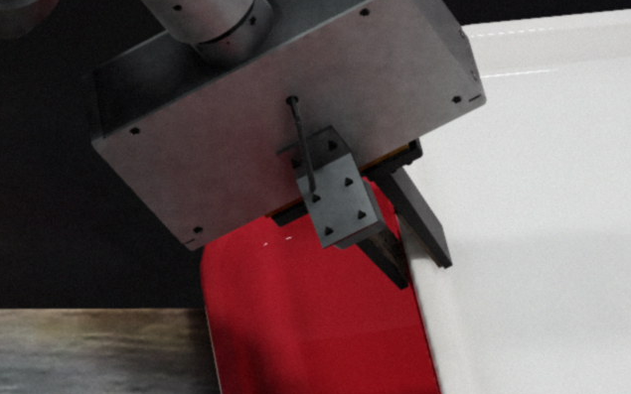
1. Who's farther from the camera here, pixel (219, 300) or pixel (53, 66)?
Pixel (53, 66) is the more distant one.
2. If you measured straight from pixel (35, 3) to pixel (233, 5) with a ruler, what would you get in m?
Roughly 0.12 m.
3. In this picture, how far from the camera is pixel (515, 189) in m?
Roughly 1.35 m.
